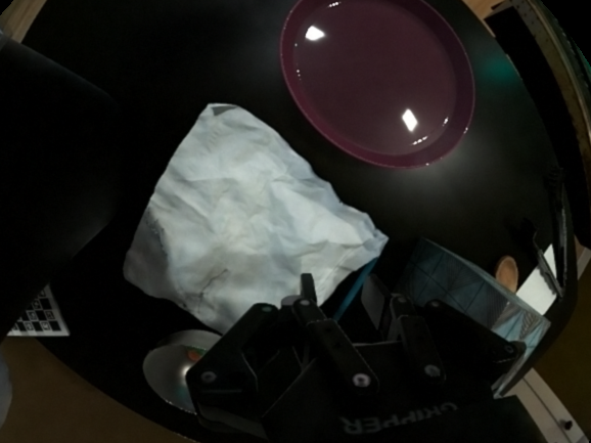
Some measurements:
Prompt: Along the direction of approach, how far does the purple plate at (339, 75) lie ahead of the tips? Reply in plain English.
Response: The purple plate at (339, 75) is 6.0 cm ahead.

Prompt: Give the fingertip-relative position of the blue pencil at (343, 306), gripper frame. Reply in plain English.
Response: Travel 2.7 cm right, 5.9 cm down and 7.2 cm forward.

Prompt: How far forward must the end effector still travel before its fingertips draw level with the crumpled cloth at (203, 255)? Reply in plain English.
Response: That'd be 6.1 cm.

Prompt: Along the gripper's forward direction, how far do the fingertips have left to pixel (515, 114)? Reply in plain English.
Response: Approx. 7.0 cm.

Prompt: In the eye-in-hand camera, how far vertically is the purple plate at (339, 75) from the gripper's approach line? Reply in plain English.
Response: Just 16.3 cm up.

Prompt: teleop check: sideways distance from claw to pixel (277, 365)? Reply in plain English.
Response: 4.1 cm left.

